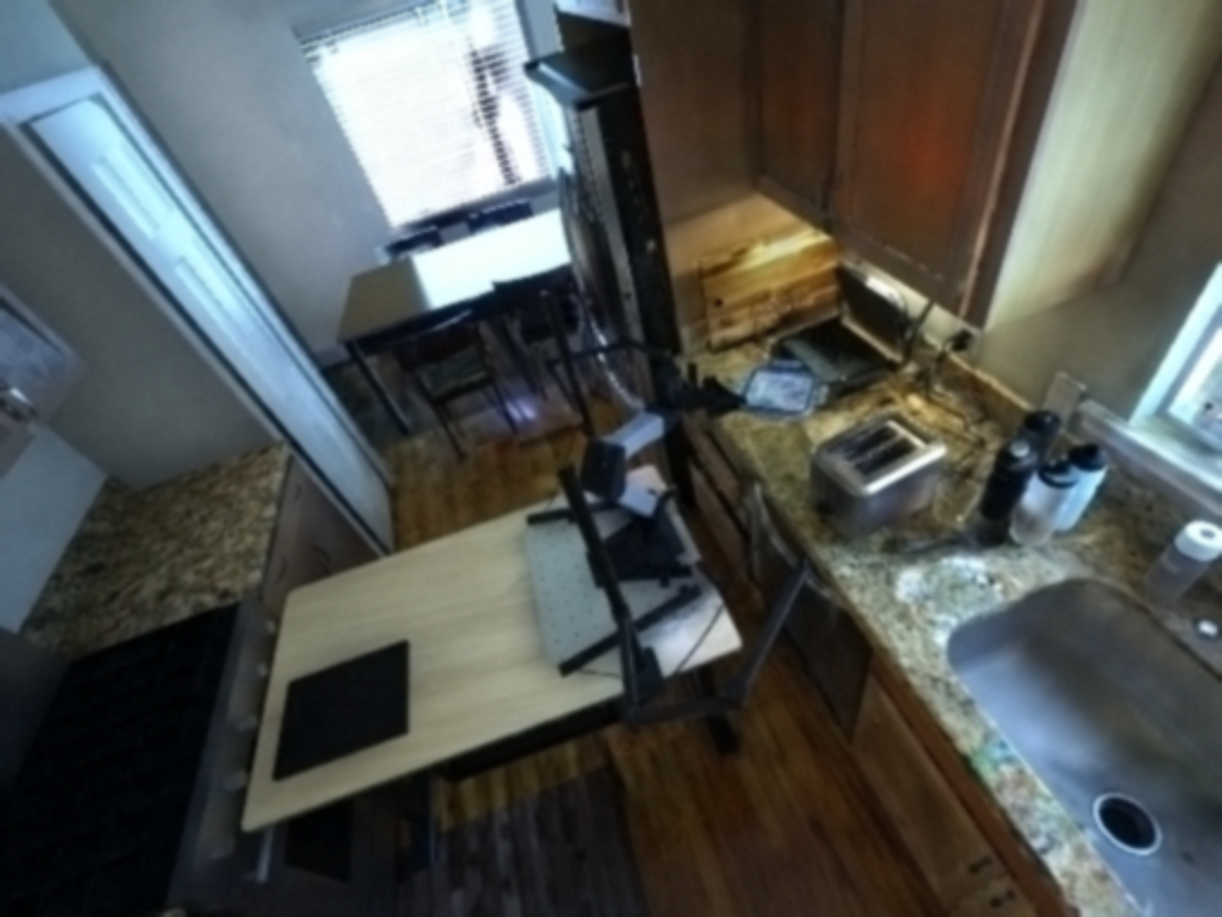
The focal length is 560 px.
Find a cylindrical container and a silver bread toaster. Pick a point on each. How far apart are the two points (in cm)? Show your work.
Cylindrical container: pixel (1168, 586), depth: about 107.9 cm
Silver bread toaster: pixel (877, 450), depth: about 128.2 cm
Offset in the image plane: about 53.8 cm
Depth offset = 128.2 - 107.9 = 20.3 cm
Distance = sqrt(offset in the image plane^2 + depth offset^2) = sqrt(53.8^2 + 20.3^2) = 57.5 cm
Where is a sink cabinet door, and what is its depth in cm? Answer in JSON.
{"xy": [917, 805], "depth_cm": 137.9}
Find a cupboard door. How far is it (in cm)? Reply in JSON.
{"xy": [779, 75], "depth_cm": 135.9}
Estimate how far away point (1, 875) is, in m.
1.221
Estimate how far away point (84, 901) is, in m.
1.109
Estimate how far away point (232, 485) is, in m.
2.065
